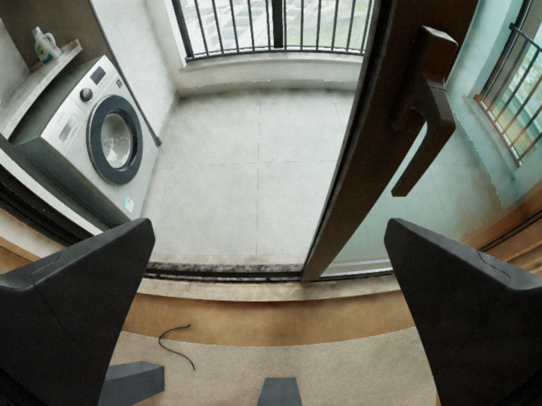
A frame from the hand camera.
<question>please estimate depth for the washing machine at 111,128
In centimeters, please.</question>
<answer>Somewhere near 95.0 centimeters.</answer>
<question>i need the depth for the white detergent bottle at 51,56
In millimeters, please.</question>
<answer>Close to 703 millimeters.</answer>
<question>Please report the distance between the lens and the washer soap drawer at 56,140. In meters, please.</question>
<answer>0.616 meters, roughly.</answer>
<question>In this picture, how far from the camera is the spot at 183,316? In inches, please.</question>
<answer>I'd say 40.9 inches.</answer>
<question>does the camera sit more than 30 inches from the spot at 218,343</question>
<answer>Yes.</answer>
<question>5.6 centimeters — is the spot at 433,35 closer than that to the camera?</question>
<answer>No.</answer>
